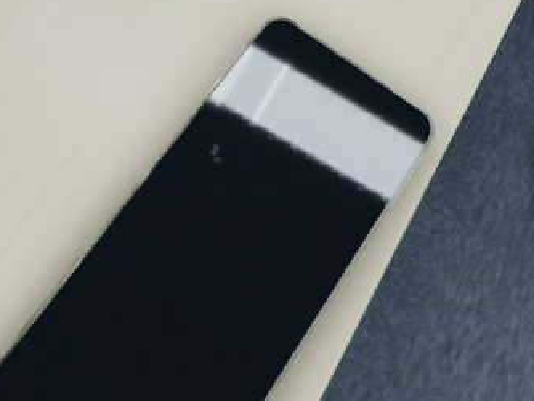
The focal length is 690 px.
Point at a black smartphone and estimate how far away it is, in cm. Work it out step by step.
Pixel: (177, 324)
Endpoints: (102, 227), (296, 356)
Span in the image = √((296 − 102)² + (356 − 227)²) = 233 px
Physical span ≈ 6.9 cm
Distance from the camera = focal length × physical span / span in the image = 690 × 6.9 / 233 = 20.4 cm
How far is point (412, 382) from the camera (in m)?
0.962
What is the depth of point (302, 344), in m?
0.209
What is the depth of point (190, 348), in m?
0.200
